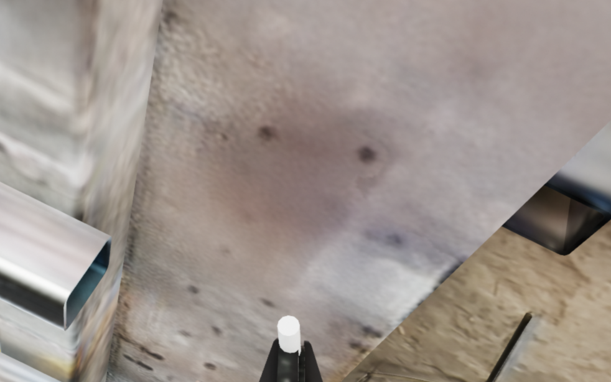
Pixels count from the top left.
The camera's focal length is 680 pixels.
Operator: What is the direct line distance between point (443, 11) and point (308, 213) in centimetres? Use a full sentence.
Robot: The actual distance between point (443, 11) and point (308, 213) is close to 9.0 centimetres.
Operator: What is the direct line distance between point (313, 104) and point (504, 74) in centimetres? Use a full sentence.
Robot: The actual distance between point (313, 104) and point (504, 74) is close to 5.2 centimetres.
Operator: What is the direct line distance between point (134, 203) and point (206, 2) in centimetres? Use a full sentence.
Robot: The actual distance between point (134, 203) and point (206, 2) is close to 10.5 centimetres.
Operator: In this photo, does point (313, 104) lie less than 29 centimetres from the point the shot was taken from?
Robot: Yes.
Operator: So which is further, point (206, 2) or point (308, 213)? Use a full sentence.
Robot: Of point (206, 2) and point (308, 213), the more remote from the camera is point (308, 213).
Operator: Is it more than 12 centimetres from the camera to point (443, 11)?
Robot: Yes.
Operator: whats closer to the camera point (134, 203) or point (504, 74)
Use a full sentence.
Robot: For point (134, 203) versus point (504, 74), closer to the camera is point (504, 74).
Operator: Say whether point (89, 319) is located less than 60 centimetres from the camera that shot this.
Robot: Yes.
